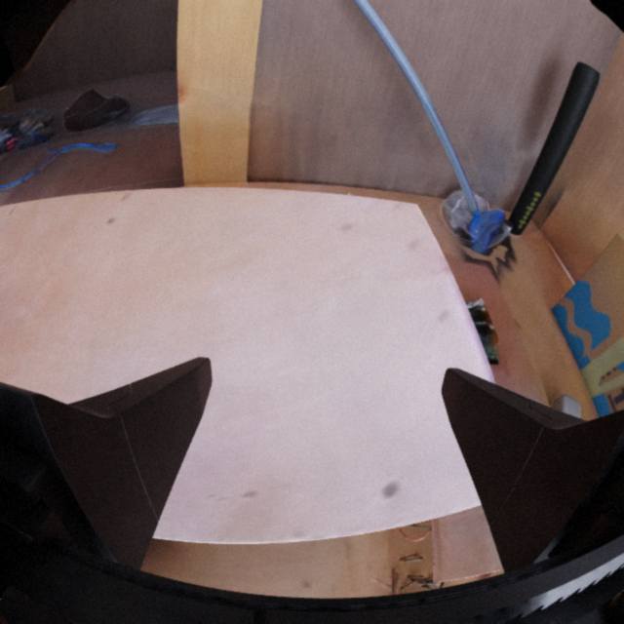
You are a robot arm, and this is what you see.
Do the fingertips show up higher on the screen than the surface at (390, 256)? No.
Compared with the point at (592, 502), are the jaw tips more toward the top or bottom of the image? Top.
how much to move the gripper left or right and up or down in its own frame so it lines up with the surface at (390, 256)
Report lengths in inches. Right: 2.4 inches / up: 0.7 inches.
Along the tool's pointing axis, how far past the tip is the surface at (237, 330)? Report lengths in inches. 4.0 inches.
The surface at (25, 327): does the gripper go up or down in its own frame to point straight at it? Down.
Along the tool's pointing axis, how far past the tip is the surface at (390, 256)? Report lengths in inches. 7.2 inches.
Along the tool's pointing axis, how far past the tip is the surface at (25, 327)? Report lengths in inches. 2.8 inches.
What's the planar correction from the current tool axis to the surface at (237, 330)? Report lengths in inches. Left: 2.2 inches / down: 0.8 inches.
